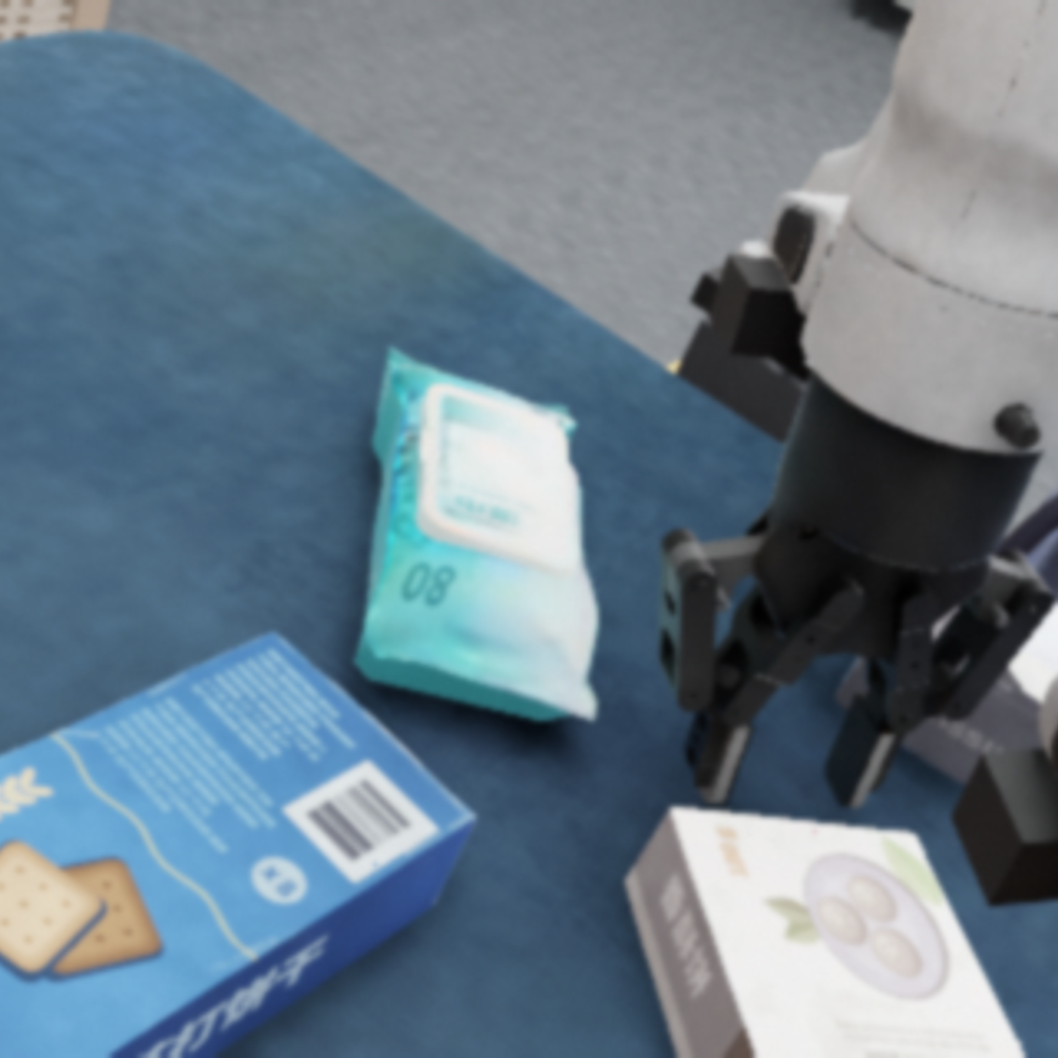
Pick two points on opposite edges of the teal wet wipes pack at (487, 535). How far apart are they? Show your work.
Physical size ~ 8.2 cm
Edge pixels: (373, 526), (581, 544)
Size in the image = sqrt((581 - 373)**2 + (544 - 526)**2) = 209 px
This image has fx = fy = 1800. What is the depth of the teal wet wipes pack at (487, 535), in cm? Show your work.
Depth = focal length * physical size / size in the image = 1800 * 8.2 / 209 = 70.6 cm
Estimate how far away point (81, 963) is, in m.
0.477
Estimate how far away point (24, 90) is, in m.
0.941
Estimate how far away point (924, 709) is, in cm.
63.2
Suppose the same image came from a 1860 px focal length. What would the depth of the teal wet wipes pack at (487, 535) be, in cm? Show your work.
Depth = focal length * physical size / size in the image = 1860 * 8.2 / 209 = 73.0 cm
